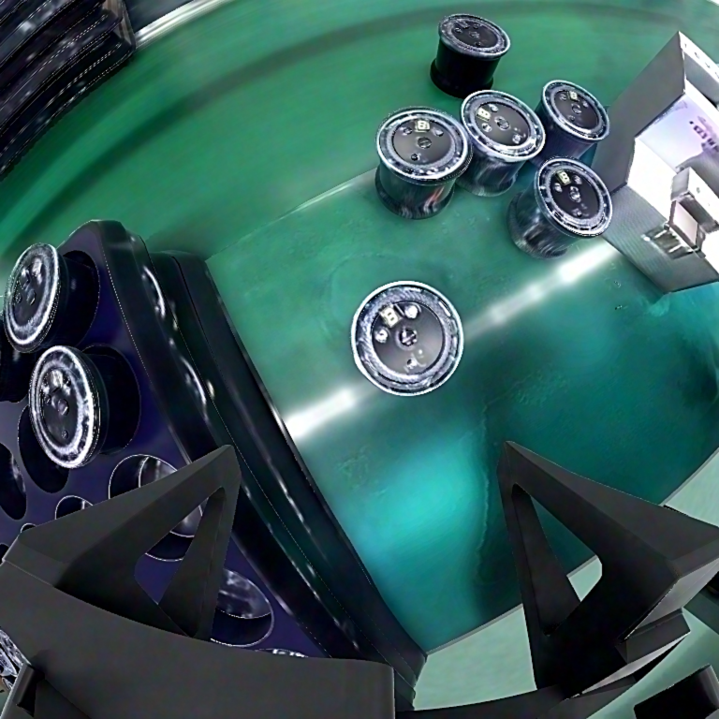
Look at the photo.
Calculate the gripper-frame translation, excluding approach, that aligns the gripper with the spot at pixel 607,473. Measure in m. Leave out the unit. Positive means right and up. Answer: (0.242, -0.145)
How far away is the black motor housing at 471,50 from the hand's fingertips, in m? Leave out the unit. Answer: 0.352
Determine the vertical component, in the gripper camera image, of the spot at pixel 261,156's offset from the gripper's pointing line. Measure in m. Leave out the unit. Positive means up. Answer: 0.130
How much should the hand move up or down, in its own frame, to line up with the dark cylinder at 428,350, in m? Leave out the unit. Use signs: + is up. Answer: -0.011
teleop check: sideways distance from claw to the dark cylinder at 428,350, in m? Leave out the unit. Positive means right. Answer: 0.038
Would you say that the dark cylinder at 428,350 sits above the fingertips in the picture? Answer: yes
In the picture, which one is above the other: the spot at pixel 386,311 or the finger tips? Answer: the spot at pixel 386,311
